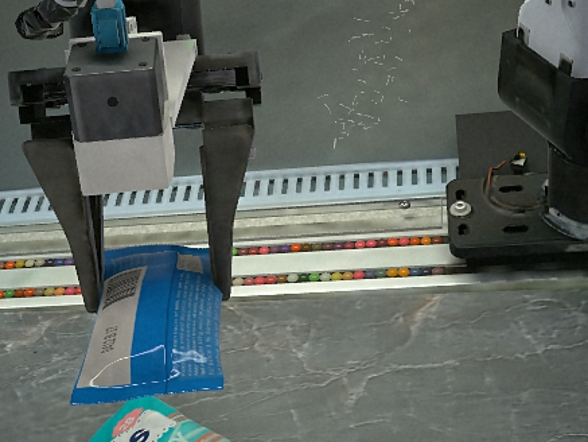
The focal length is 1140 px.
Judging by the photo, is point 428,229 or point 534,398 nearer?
point 534,398

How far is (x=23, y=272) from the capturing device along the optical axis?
852 millimetres

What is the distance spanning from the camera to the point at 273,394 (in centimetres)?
72.9

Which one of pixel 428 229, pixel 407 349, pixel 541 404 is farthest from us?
pixel 428 229

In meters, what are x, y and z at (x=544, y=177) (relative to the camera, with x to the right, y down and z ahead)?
(0.176, -0.031, 0.804)

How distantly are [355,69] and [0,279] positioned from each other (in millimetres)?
339

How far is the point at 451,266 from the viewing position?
2.601 feet

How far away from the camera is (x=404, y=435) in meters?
0.692

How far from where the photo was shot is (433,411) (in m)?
0.702

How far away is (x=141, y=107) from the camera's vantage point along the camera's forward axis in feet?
1.239

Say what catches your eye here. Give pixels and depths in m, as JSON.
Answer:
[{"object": "blue snack packet", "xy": [166, 294], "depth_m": 0.463}]

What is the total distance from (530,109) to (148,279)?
31.1 centimetres

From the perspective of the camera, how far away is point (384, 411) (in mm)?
707

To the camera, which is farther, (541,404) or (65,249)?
(65,249)

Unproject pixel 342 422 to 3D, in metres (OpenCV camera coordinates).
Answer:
(0.030, 0.123, 0.706)

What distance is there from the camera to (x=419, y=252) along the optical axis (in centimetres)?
80.5

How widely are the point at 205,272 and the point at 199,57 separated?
0.310 feet

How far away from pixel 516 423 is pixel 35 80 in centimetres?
37.5
